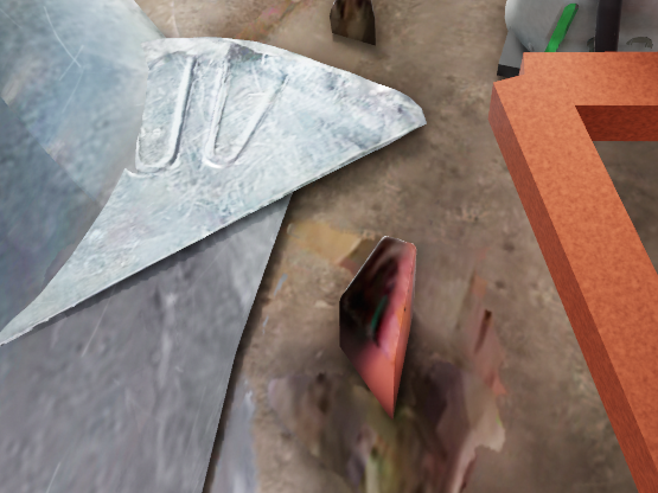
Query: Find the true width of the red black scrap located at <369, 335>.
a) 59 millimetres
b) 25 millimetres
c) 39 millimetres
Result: a)
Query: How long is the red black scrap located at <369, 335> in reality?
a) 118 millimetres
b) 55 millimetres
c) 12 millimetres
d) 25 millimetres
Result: a)
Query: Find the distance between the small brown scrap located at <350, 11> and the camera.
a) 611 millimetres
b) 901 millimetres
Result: a)
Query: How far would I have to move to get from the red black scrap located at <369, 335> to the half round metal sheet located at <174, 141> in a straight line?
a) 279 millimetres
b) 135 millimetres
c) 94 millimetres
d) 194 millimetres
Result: a)
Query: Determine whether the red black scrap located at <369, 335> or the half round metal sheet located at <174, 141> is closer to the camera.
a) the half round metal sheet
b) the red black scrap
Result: b)
